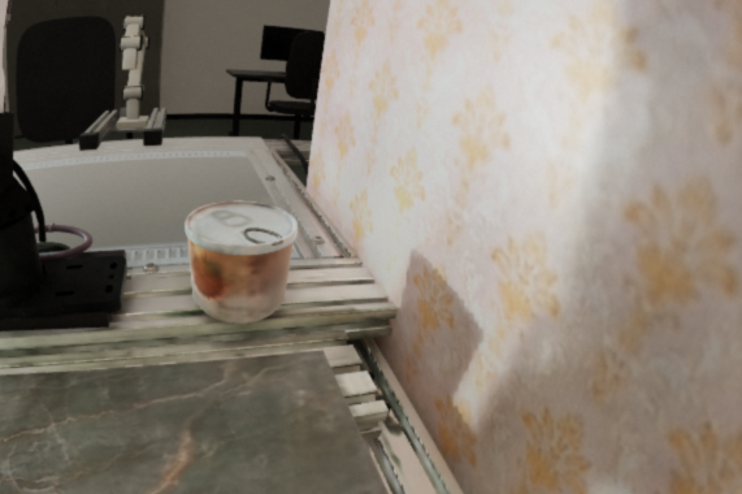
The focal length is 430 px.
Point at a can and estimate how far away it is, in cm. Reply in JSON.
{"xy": [234, 273], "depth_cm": 27.4}
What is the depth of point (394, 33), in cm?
30.3
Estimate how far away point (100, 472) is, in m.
0.186
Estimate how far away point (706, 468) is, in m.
0.110
